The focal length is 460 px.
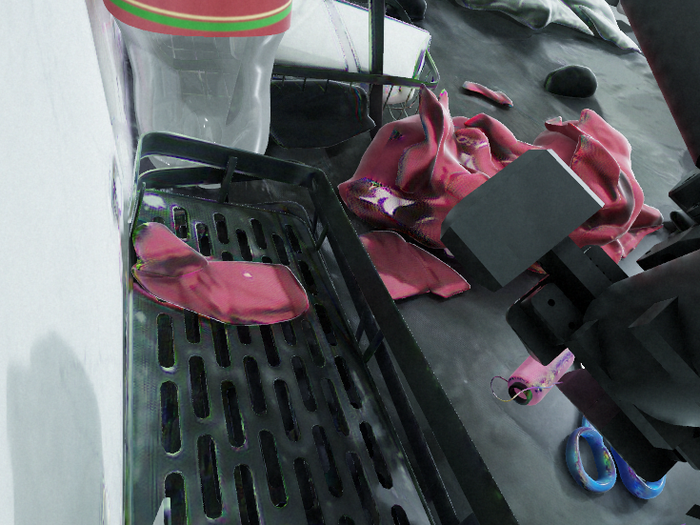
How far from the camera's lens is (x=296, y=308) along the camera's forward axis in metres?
0.283

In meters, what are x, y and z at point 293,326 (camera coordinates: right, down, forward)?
(-0.034, 0.038, 0.277)

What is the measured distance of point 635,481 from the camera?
28.4cm

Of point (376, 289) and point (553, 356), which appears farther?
point (376, 289)

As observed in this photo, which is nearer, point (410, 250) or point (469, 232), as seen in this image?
point (469, 232)

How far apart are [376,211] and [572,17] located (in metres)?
0.636

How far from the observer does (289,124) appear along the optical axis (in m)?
0.421

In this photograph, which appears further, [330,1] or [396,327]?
[330,1]

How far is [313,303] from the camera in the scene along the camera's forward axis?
301 millimetres

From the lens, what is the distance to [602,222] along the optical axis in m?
0.366

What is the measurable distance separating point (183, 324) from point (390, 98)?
35.2 cm

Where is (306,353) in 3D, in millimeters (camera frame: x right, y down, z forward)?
(-25, 52, 264)

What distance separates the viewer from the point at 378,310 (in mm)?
261

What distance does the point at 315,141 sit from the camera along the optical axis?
41.7 cm

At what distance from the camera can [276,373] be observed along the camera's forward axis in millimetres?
244

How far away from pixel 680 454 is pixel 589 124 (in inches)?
14.07

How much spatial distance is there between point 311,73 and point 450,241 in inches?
10.93

